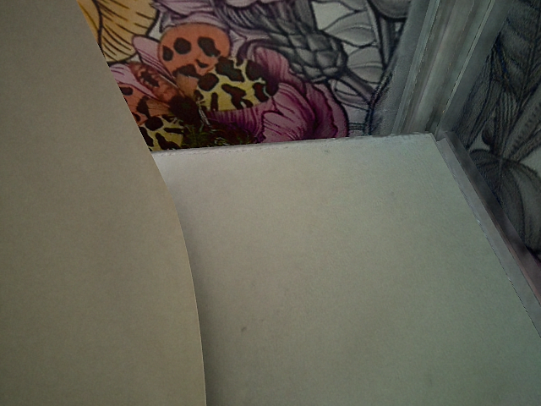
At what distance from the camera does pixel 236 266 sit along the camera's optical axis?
16.8 centimetres

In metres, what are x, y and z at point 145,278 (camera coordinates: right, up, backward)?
(-0.032, -0.019, -0.077)

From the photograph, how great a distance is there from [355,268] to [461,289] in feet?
0.17

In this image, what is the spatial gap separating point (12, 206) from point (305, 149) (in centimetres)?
19.8

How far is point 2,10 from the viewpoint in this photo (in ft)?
0.15

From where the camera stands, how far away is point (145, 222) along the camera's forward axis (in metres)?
0.09

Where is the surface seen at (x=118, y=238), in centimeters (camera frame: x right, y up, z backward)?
(-3.4, -0.8, -6.7)

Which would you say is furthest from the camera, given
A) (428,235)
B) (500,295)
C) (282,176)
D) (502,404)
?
(282,176)

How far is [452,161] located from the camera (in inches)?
8.93

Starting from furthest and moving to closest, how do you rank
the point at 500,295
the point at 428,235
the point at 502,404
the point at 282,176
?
the point at 282,176
the point at 428,235
the point at 500,295
the point at 502,404

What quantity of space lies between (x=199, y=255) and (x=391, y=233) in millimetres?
111

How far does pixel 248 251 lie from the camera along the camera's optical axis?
173 mm

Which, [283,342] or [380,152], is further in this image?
[380,152]

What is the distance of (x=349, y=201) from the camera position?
0.622ft

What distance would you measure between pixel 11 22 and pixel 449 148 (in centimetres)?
25.9

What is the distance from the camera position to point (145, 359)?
0.07 m

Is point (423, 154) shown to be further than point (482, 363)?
Yes

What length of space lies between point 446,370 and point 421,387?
0.01 meters

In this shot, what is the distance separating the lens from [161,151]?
23.5cm

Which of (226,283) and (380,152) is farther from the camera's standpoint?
(380,152)

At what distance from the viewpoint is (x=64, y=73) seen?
0.06 metres

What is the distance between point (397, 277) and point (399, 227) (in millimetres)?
32

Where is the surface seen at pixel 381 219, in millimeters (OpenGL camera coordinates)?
(66, -10, -179)
